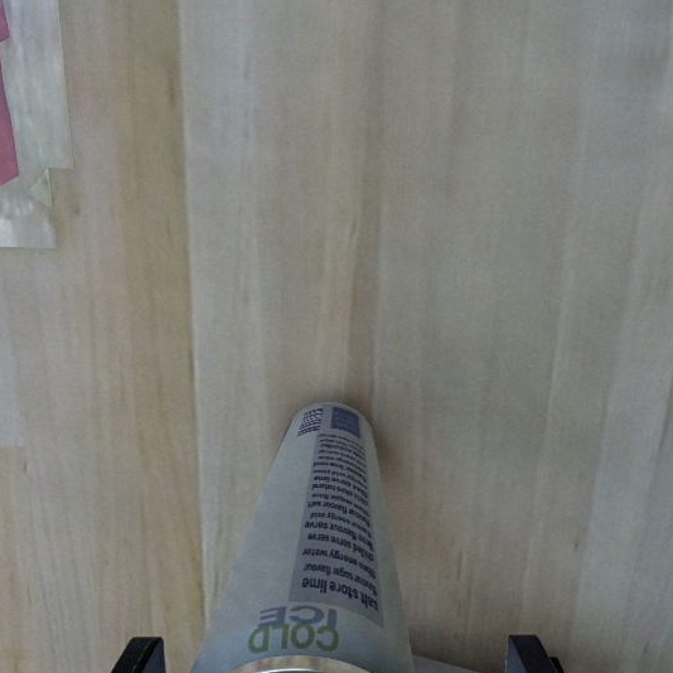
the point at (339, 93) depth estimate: 17 centimetres
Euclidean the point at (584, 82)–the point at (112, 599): 40 centimetres
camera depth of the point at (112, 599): 23 centimetres
